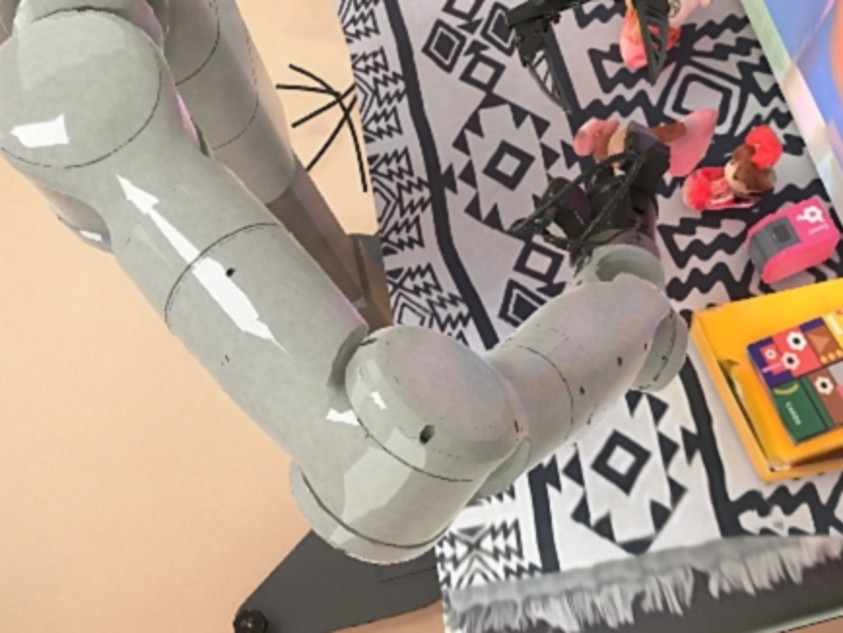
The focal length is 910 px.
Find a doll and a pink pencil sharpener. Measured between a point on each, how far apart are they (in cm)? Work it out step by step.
Doll: at (752, 167), depth: about 97.0 cm
Pink pencil sharpener: at (793, 232), depth: about 95.5 cm
Gap across the image: about 8.0 cm
Depth gap = 97.0 - 95.5 = 1.5 cm
Straight-line distance = sqrt(gap across the image^2 + depth gap^2) = sqrt(8.0^2 + 1.5^2) = 8.1 cm
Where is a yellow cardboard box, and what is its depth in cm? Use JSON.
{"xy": [752, 319], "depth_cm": 93.6}
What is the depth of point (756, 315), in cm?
93.6
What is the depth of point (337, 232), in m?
1.17
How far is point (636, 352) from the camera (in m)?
0.66
